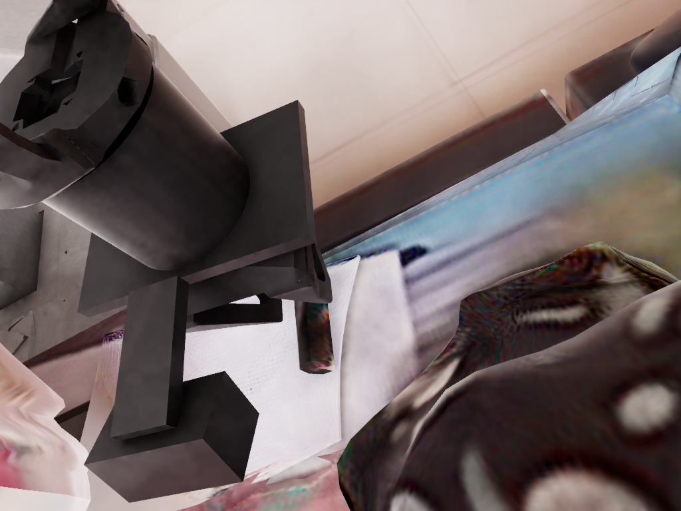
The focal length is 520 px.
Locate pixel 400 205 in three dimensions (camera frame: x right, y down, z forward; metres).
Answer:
(0.036, -0.030, 0.312)

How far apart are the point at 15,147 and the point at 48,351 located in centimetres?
30.9

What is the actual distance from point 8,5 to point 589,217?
2.122 feet

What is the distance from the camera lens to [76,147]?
0.134 meters

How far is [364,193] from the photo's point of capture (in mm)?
326

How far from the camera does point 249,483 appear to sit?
0.263 m

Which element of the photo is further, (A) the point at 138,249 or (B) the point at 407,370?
(B) the point at 407,370

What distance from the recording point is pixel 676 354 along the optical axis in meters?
0.116

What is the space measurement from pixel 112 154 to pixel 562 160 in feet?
0.745

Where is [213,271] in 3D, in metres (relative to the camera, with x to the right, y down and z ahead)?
(-0.046, 0.006, 0.189)

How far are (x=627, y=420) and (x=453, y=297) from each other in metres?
0.159

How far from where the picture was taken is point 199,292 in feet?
0.679

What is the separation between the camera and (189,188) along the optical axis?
17.0cm

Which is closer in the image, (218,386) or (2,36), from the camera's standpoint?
(218,386)

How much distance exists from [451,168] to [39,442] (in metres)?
0.253

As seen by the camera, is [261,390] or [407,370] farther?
[261,390]

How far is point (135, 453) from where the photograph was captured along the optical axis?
0.149 m

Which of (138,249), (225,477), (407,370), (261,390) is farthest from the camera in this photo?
(261,390)

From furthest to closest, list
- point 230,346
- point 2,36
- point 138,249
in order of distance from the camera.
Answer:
point 2,36, point 230,346, point 138,249

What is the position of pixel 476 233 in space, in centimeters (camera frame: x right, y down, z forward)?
(7.3, -1.2, 28.2)

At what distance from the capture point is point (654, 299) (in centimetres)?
13.6

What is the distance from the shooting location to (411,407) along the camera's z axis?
0.676ft

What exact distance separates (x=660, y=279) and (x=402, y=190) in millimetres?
148
